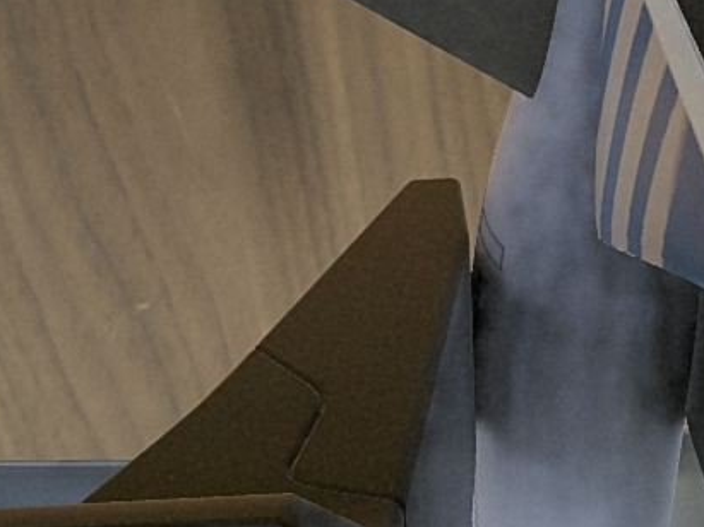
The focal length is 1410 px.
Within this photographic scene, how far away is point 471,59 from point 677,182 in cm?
2.5

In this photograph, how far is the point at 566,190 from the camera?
84mm

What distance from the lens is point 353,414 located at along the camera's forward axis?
2.79 inches

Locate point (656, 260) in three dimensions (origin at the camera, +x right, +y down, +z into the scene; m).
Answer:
(0.014, 0.000, 0.065)

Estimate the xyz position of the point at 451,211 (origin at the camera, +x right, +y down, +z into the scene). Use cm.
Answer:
(0.7, -0.4, 10.1)

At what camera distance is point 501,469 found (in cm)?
10.7

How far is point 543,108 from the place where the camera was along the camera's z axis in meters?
0.08

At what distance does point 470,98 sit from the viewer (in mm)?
342

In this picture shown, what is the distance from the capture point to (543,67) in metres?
0.08

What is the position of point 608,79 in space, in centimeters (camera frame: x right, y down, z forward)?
(1.4, -1.0, 7.4)

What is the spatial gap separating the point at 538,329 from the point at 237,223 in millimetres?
246

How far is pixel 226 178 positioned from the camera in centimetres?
32.7

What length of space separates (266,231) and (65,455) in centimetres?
7.7

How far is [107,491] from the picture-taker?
0.07m

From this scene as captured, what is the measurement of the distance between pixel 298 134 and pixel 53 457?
4.06 inches

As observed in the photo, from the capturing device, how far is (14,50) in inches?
11.26
